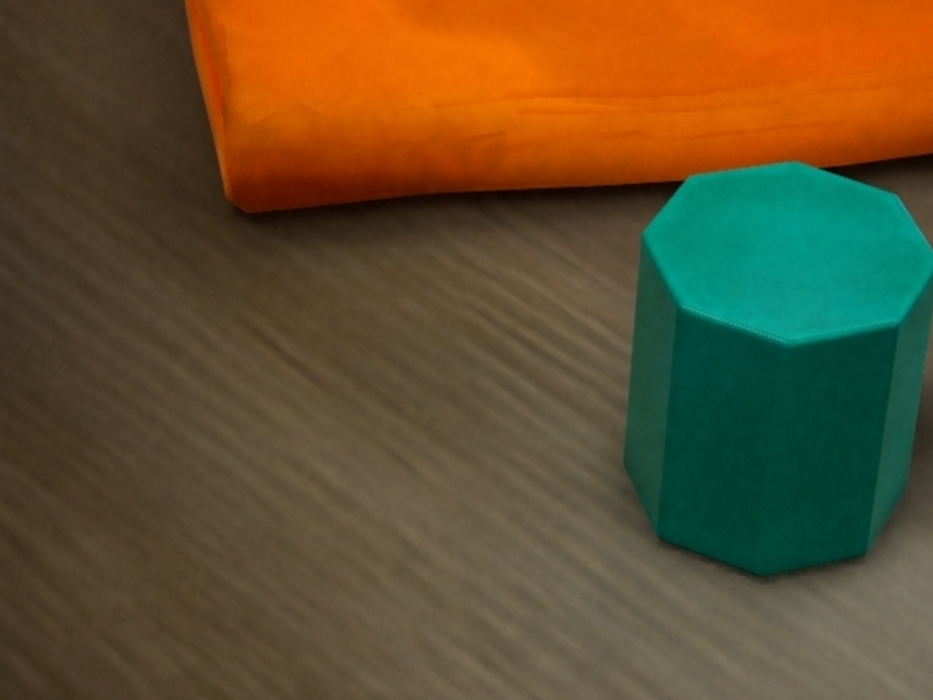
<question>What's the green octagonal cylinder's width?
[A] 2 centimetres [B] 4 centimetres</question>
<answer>[B]</answer>
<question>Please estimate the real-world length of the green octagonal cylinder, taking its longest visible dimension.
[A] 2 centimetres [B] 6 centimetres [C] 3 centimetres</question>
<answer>[B]</answer>
